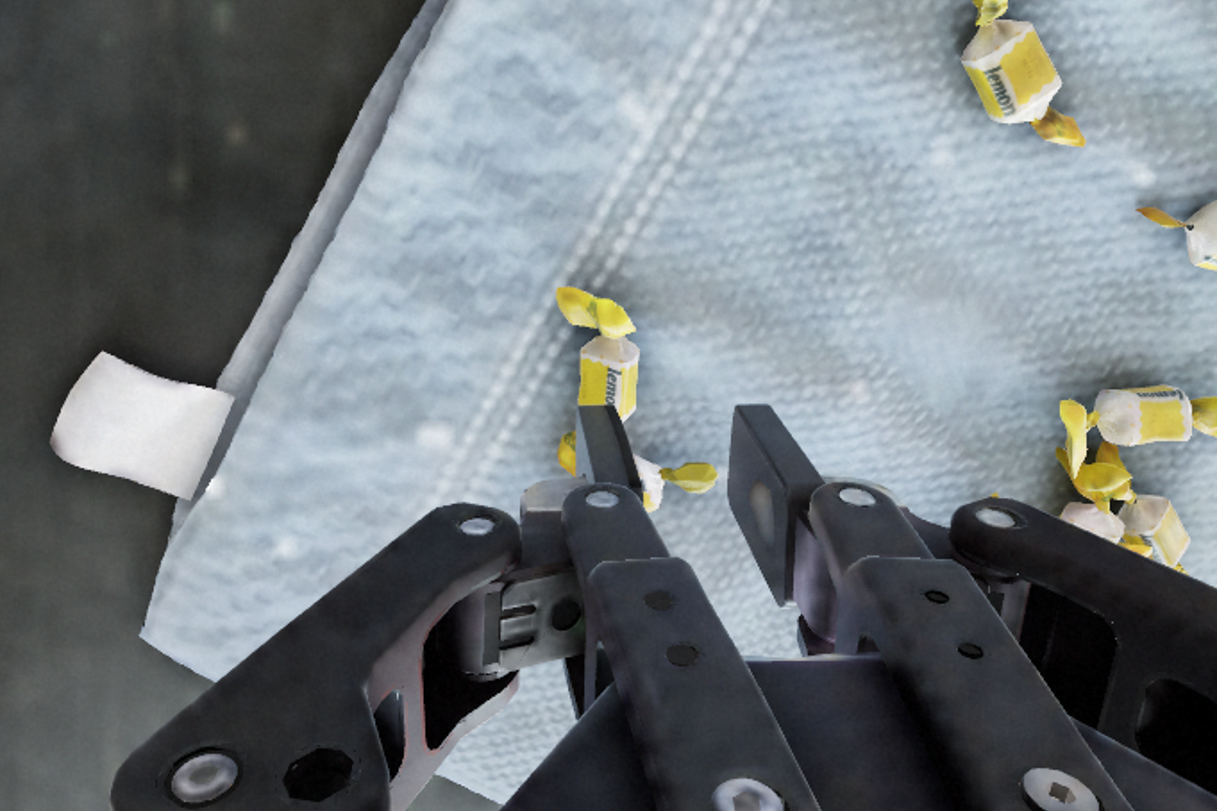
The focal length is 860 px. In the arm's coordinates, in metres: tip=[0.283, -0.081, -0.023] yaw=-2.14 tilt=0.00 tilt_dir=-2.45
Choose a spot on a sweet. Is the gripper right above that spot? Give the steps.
Sweet: at (1119, 417)
Where the gripper would land: (631, 361)
Error right in the image ≈ 0.135 m
Error up in the image ≈ -0.016 m
Image right, in the arm's axes = (cos(yaw), sin(yaw)) = (cos(-2.14), sin(-2.14)) = (-0.539, -0.842)
Image up, in the arm's axes = (-sin(yaw), cos(yaw)) = (0.842, -0.539)
Move = error right × image right + error up × image up = 0.135 × (-0.539, -0.842) + (-0.016) × (0.842, -0.539) = (-0.086, -0.105) m
New position = tip + move = (0.283, -0.081) + (-0.086, -0.105) = (0.197, -0.186) m
Distance to move = √((-0.086)² + (-0.105)²) = 0.136 m
Lined up (within 0.02 m)? 0.136 ≥ 0.02, so no
